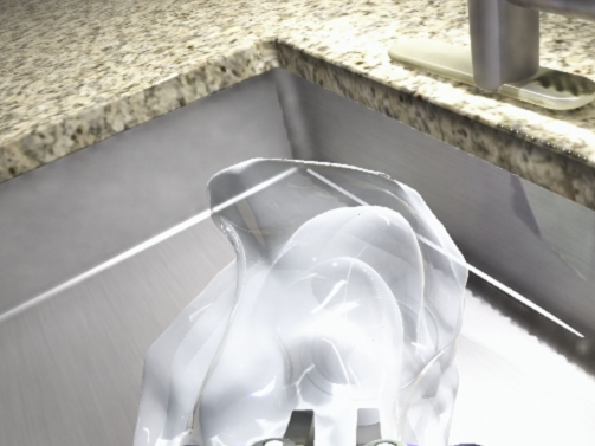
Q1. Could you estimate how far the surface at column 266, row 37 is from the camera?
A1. 606 millimetres

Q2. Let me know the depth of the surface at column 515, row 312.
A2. 447 millimetres

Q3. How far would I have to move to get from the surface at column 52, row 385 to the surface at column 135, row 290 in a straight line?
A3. 116 millimetres

